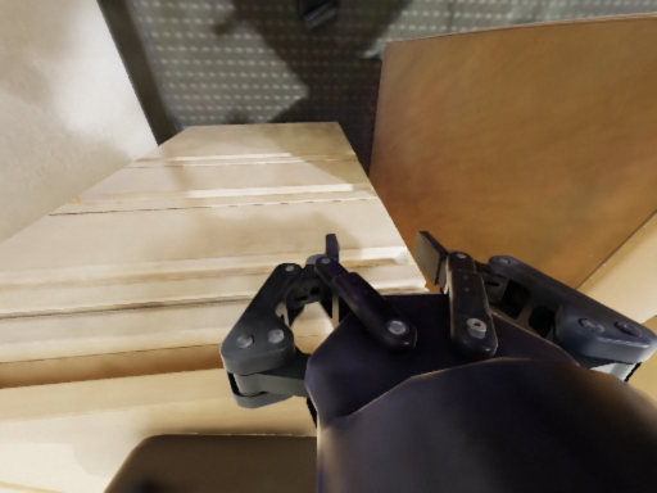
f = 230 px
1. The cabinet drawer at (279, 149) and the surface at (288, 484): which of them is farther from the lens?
cabinet drawer at (279, 149)
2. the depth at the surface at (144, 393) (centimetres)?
14.1
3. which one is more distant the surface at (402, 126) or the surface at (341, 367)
surface at (402, 126)
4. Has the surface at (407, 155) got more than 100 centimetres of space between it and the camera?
no
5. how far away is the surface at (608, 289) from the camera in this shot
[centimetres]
16.5
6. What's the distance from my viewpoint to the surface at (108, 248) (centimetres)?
21.7
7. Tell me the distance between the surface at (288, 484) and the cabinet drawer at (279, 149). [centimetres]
45.4
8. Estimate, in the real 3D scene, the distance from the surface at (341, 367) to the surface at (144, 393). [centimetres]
14.4
